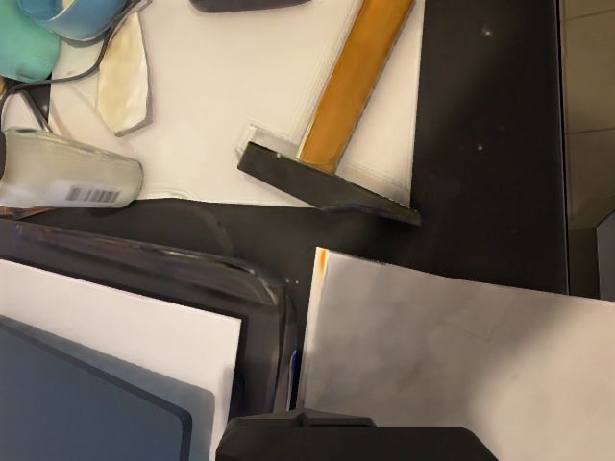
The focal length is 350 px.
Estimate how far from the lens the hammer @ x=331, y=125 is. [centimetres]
About 16cm
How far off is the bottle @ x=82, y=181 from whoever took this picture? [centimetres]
About 19cm
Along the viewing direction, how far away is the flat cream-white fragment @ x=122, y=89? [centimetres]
About 23cm
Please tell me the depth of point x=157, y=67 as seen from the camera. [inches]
About 9in
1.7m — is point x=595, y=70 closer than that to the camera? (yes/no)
Yes
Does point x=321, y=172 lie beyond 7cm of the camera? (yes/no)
Yes
